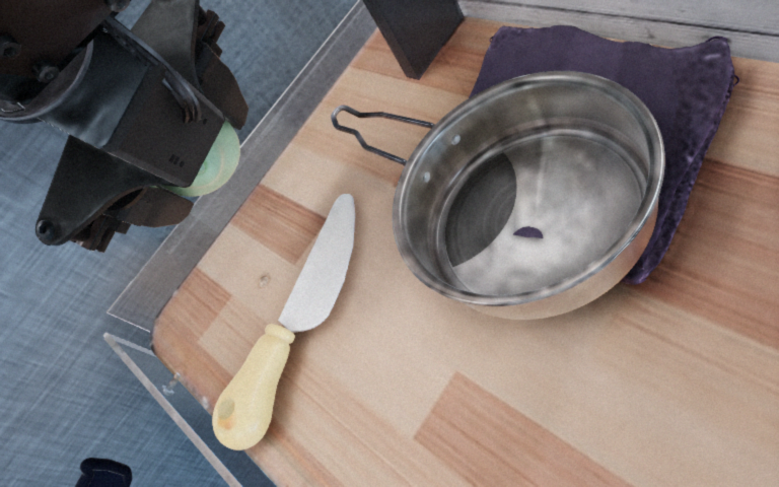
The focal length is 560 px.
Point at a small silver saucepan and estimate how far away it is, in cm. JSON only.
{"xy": [589, 130], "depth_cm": 22.6}
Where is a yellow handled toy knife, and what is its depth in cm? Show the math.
Position in the image: (320, 270)
Endpoints: (225, 446), (354, 207)
Apparent size = √((354 − 225)² + (446 − 207)²) = 272 px
Actual size ≈ 12.4 cm
Distance = focal length × actual size / apparent size = 560 × 12.4 / 272 = 25.5 cm
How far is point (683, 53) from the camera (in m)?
0.23
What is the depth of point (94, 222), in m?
0.20
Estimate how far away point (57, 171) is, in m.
0.19
